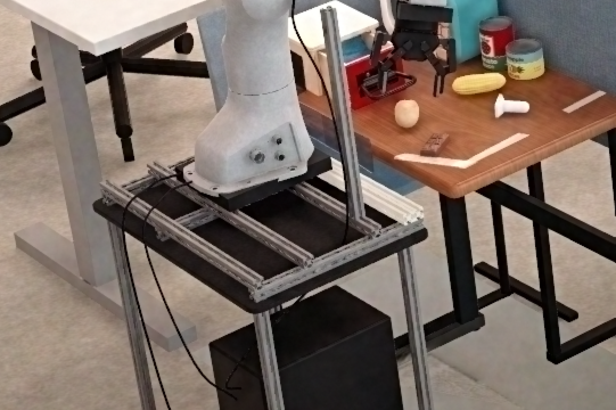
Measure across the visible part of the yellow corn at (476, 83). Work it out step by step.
Real size ~ 9.3 cm
Endpoints: (452, 86), (505, 80)
Size in pixels = sqrt((505 - 452)**2 + (86 - 80)**2) = 53 px
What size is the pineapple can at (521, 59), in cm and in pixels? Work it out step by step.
Real size ~ 6.3 cm
Endpoints: (506, 61), (542, 57)
Size in pixels = sqrt((542 - 506)**2 + (61 - 57)**2) = 36 px
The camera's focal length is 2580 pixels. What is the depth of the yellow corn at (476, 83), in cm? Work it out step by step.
Distance = focal length * real size / size in pixels = 2580 * 9.3 / 53 = 452.7 cm
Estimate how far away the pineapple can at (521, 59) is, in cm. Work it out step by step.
Distance = focal length * real size / size in pixels = 2580 * 6.3 / 36 = 451.5 cm
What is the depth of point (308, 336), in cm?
419.9
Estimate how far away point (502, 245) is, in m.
5.121
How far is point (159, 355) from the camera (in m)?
5.153
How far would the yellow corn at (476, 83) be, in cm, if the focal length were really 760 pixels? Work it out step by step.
Distance = focal length * real size / size in pixels = 760 * 9.3 / 53 = 133.4 cm
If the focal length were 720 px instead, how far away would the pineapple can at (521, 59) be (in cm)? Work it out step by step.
Distance = focal length * real size / size in pixels = 720 * 6.3 / 36 = 126.0 cm
